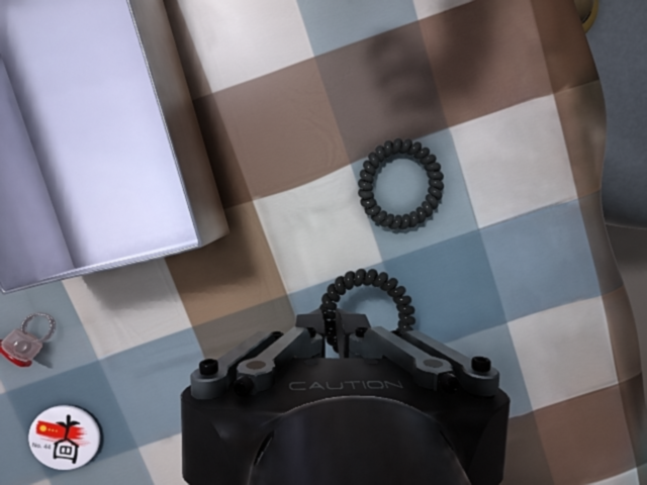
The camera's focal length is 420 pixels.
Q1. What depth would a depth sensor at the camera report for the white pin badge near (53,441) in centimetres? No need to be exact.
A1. 27

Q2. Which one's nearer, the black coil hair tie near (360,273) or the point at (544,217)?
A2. black coil hair tie near (360,273)

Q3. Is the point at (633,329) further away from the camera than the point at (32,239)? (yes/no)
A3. Yes

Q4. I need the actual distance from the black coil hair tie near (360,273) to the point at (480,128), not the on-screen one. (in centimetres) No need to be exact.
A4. 12

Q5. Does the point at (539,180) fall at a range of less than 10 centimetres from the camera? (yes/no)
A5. No

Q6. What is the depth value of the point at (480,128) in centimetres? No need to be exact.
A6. 26

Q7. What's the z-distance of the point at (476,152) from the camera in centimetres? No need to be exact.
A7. 26

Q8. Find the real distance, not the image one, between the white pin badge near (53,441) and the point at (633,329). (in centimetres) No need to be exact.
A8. 39

